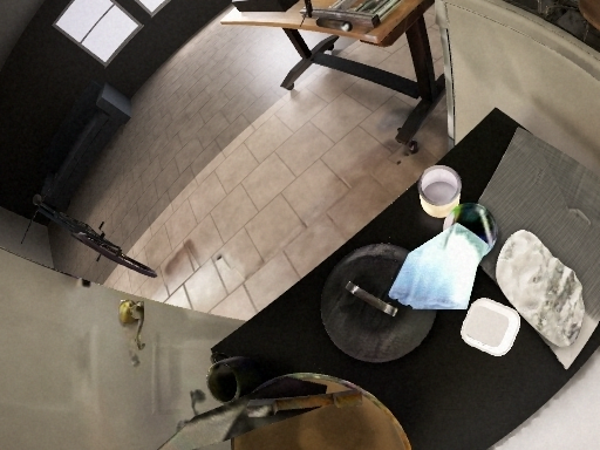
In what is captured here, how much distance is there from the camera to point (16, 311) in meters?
0.337

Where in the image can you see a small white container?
[503, 321]

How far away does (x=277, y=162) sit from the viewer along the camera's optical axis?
1759 millimetres

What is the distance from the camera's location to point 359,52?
179.9 cm

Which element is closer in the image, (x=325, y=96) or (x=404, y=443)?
(x=404, y=443)

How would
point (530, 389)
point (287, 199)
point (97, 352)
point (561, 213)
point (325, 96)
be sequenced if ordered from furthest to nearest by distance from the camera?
point (325, 96) → point (287, 199) → point (97, 352) → point (561, 213) → point (530, 389)

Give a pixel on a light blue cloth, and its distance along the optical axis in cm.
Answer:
(436, 284), 43.5 cm

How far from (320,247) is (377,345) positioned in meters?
0.979

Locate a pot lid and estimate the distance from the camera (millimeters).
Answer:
[386, 324], 450 millimeters

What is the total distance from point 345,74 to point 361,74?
287 millimetres

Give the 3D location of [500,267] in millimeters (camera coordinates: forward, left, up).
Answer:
(389, -339, -72)

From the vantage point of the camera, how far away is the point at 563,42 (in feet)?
0.945

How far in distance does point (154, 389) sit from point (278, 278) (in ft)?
3.082

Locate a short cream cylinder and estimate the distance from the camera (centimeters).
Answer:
(436, 184), 51.4 centimeters

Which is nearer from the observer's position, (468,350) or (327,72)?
(468,350)

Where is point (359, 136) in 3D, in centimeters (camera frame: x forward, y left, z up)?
(154.3, -33.9, 50.8)

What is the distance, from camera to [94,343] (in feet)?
1.576

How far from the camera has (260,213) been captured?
167.4 cm

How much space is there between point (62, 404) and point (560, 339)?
950 mm

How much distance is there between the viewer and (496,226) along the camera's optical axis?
0.418 metres

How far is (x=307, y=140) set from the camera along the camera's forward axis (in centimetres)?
170.8
